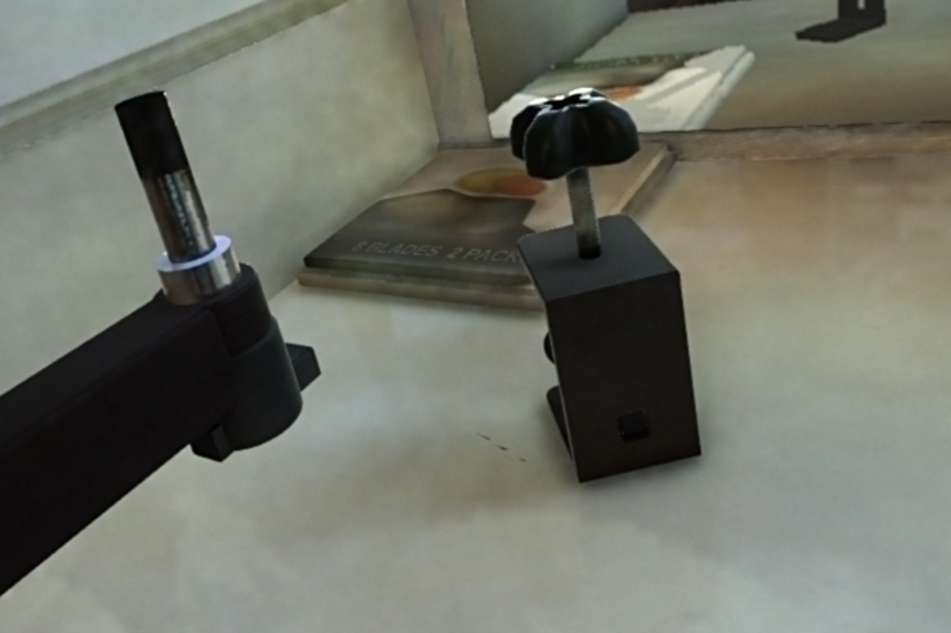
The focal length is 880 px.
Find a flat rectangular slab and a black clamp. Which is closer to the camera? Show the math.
Flat rectangular slab: pixel (354, 284), depth ≈ 47.5 cm
Black clamp: pixel (613, 414), depth ≈ 29.0 cm
Comparison: 29.0 < 47.5
Closer: black clamp
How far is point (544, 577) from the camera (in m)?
0.268
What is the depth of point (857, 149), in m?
0.490
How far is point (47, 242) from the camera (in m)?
0.381
